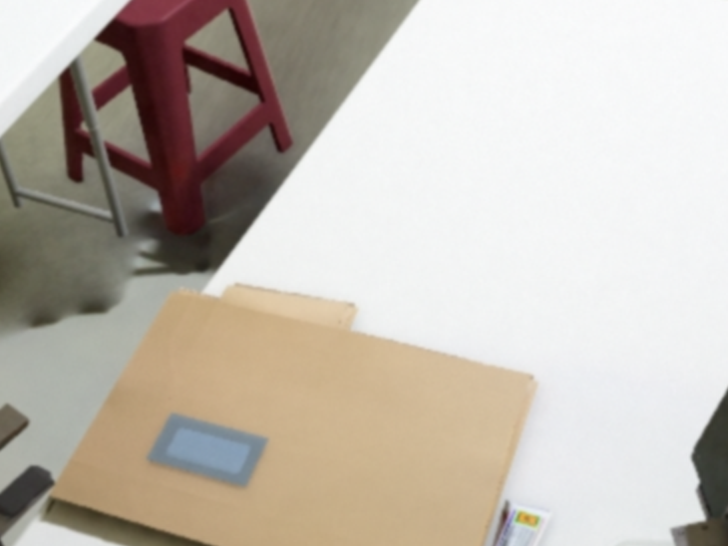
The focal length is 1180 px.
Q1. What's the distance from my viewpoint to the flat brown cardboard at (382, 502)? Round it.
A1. 99 centimetres

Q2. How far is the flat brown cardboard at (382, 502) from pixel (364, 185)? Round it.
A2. 41 centimetres

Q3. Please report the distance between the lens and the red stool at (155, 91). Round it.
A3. 213 centimetres

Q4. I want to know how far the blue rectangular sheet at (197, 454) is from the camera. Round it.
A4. 102 centimetres

